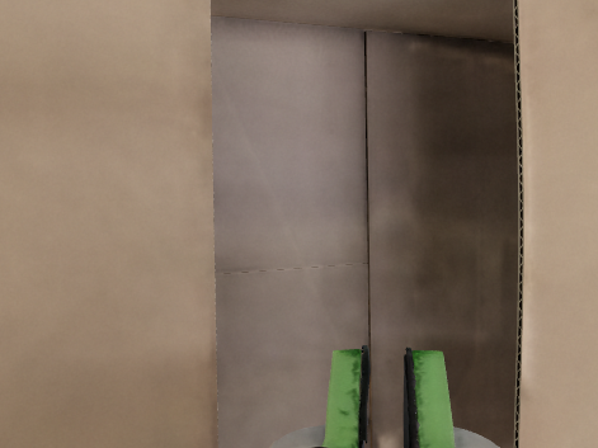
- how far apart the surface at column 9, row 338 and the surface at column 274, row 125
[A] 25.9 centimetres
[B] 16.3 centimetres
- B
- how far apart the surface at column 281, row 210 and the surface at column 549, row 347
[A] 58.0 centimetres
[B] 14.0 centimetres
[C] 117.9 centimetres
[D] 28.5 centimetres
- B
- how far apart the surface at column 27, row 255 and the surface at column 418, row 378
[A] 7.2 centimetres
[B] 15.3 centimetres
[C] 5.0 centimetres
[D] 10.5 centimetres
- D
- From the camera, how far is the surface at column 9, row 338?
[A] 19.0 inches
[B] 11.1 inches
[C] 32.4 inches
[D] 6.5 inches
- D
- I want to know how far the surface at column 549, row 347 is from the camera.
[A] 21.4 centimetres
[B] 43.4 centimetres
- A
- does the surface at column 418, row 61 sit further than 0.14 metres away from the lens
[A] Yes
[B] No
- A
